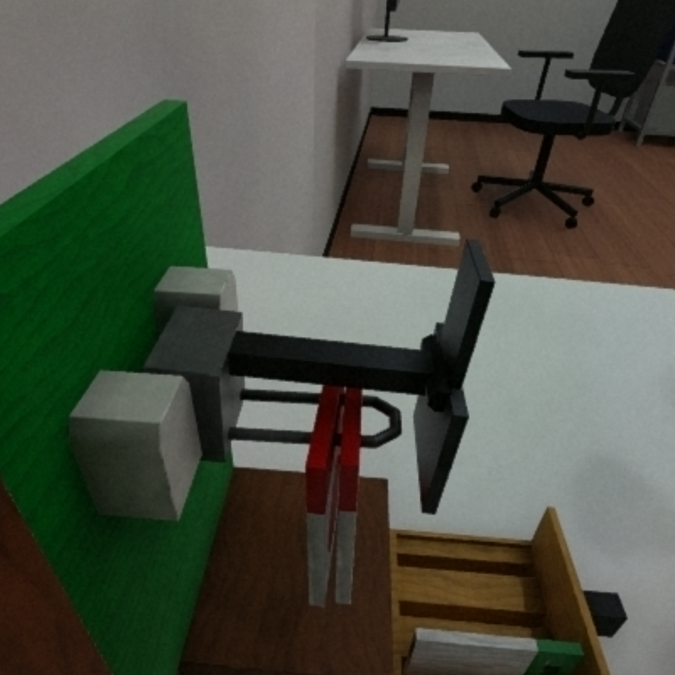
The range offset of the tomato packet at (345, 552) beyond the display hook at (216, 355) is 2.0 centimeters.
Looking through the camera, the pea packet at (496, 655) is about 21.9 centimeters away.
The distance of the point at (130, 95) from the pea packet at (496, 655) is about 52.1 centimeters.
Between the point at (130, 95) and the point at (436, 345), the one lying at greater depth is the point at (130, 95).
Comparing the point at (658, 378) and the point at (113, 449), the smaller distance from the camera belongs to the point at (113, 449).
